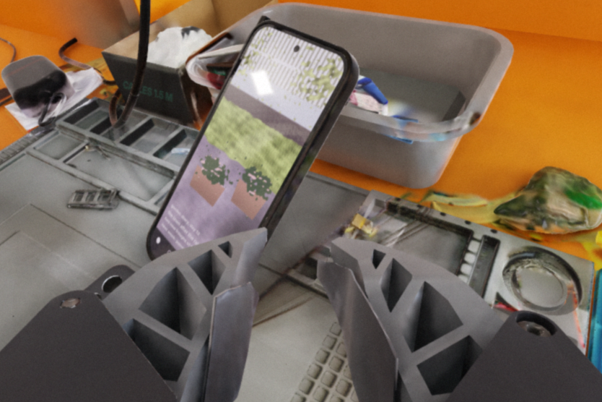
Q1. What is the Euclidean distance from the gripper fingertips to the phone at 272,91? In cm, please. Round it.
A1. about 12 centimetres

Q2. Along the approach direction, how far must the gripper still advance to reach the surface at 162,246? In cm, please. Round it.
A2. about 11 centimetres

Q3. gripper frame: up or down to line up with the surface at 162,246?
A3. down

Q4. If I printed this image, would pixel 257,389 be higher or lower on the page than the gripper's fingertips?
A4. lower

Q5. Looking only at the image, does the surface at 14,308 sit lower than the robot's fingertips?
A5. yes

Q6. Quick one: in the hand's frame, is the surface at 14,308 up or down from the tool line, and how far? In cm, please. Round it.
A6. down: 9 centimetres

